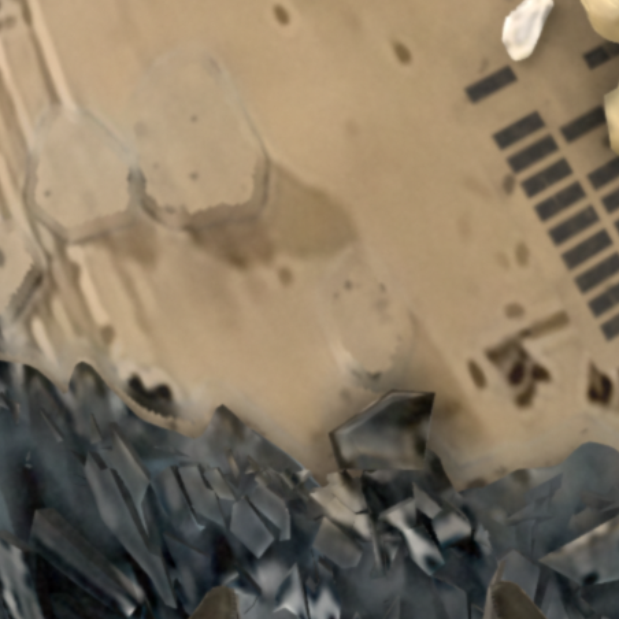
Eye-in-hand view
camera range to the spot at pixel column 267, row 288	5.4 inches
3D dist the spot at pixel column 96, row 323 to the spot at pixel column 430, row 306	2.8 inches
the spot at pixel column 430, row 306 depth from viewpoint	5.2 inches
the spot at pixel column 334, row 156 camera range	5.3 inches
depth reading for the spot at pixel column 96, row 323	5.6 inches
